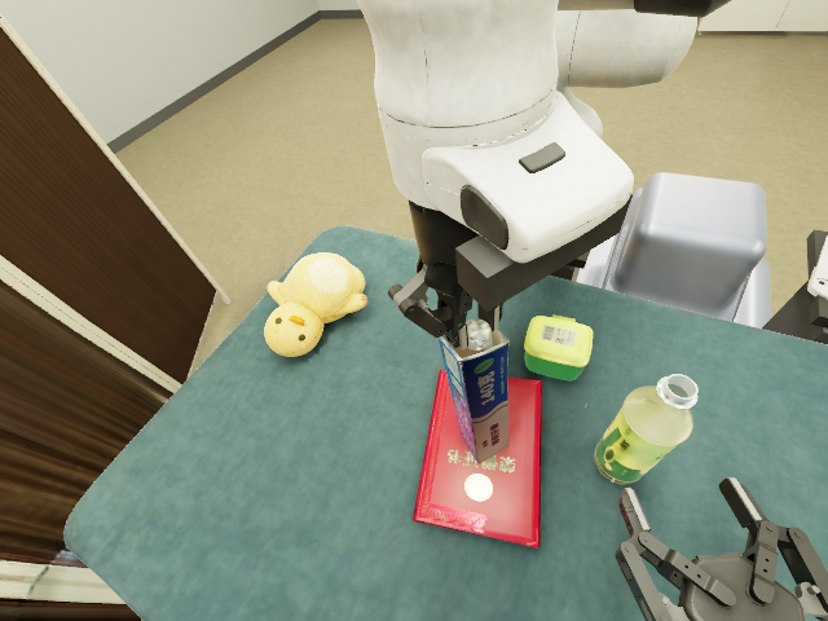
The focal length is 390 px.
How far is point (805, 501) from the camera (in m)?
0.456
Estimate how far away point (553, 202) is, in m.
0.161
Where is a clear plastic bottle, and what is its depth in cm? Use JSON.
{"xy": [633, 444], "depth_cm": 40.1}
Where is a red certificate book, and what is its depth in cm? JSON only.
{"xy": [510, 501], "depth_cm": 48.9}
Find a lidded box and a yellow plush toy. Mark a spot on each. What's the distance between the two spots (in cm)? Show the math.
Lidded box: pixel (562, 353), depth ≈ 54.3 cm
Yellow plush toy: pixel (296, 318), depth ≈ 62.6 cm
Difference across the image ≈ 39.7 cm
Depth difference = 62.6 − 54.3 = 8.3 cm
Distance = √(difference across the image² + depth difference²) = √(39.7² + 8.3²) = 40.6 cm
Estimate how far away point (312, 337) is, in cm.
65.4
